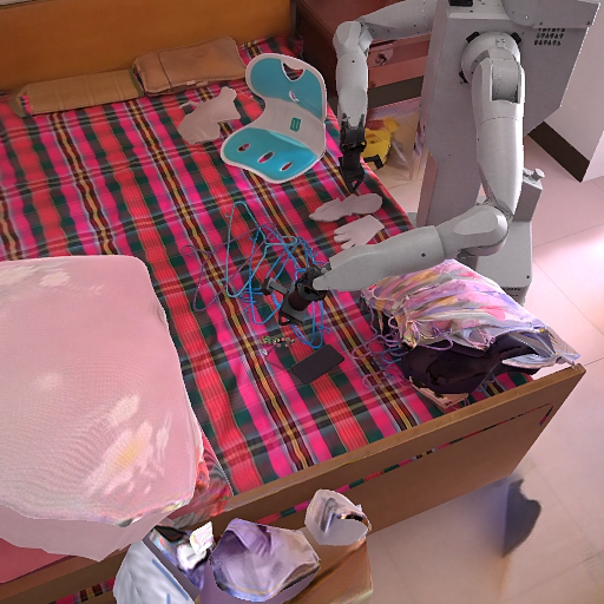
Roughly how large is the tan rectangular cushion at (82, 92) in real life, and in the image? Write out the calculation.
Real span ≈ 43.0 cm
Opposite edges: (29, 103), (139, 81)
Apparent span = √((139 - 29)² + (103 - 81)²) = 112 px
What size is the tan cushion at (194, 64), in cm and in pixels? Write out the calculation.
Real span ≈ 42.6 cm
Opposite edges: (141, 78), (239, 54)
Apparent span = √((239 - 141)² + (78 - 54)²) = 101 px
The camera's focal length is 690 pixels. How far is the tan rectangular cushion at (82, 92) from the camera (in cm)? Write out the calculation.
Depth = focal length · real span / apparent span = 690 · 43.0 / 112 = 264.9 cm
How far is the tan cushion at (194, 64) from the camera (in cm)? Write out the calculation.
Depth = focal length · real span / apparent span = 690 · 42.6 / 101 = 291.0 cm
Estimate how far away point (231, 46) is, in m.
2.90
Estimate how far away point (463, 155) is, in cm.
216.5
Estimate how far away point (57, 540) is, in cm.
124.4
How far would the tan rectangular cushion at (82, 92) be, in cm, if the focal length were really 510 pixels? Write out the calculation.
Depth = focal length · real span / apparent span = 510 · 43.0 / 112 = 195.8 cm
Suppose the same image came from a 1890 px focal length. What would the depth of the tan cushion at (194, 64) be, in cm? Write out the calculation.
Depth = focal length · real span / apparent span = 1890 · 42.6 / 101 = 797.2 cm
